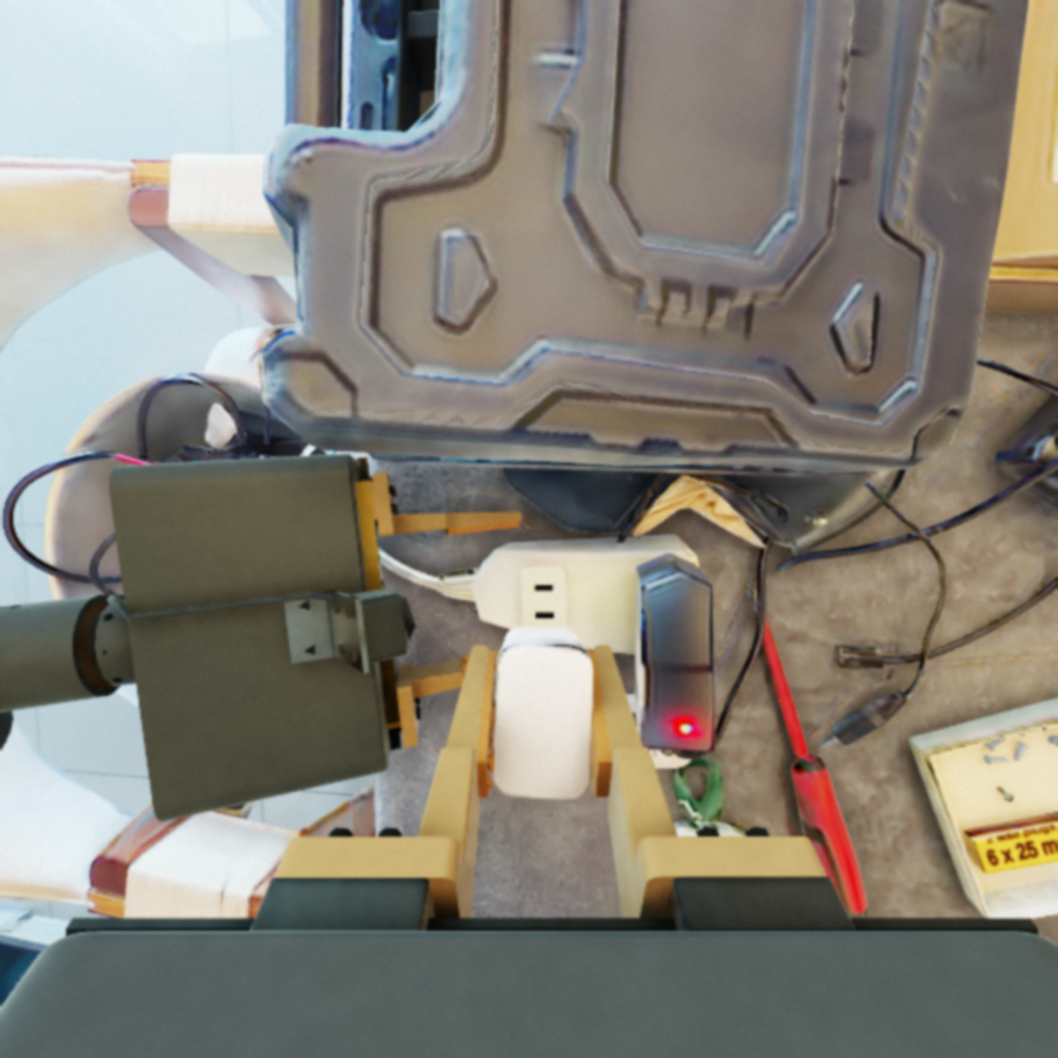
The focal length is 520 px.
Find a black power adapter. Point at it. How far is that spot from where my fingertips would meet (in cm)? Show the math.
Where the fingertips would meet: at (541, 667), depth ~ 14.2 cm
Black power adapter: at (678, 594), depth ~ 18.7 cm
Ahead = object depth - fingertip depth = 18.7 - 14.2 = 4.5 cm
Right of the fingertips ~ 5.0 cm
Down from the fingertips ~ -1.4 cm
Distance = sqrt(ahead**2 + right**2 + down**2) = sqrt(4.5**2 + 5.0**2 + (-1.4)**2) = 6.9 cm
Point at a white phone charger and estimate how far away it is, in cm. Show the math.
Position in the image: (554, 759)
Edge pixels: (541, 798), (544, 626)
Apparent span = sqrt((544 - 541)**2 + (798 - 626)**2) = 172 px
Actual span ~ 4.3 cm
Distance from the camera = focal length * actual span / apparent span = 520 * 4.3 / 172 = 13.0 cm
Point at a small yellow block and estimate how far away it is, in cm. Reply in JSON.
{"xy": [986, 843], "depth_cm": 23.7}
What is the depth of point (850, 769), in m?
0.26
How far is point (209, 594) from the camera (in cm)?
20.5
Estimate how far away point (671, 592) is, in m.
0.19
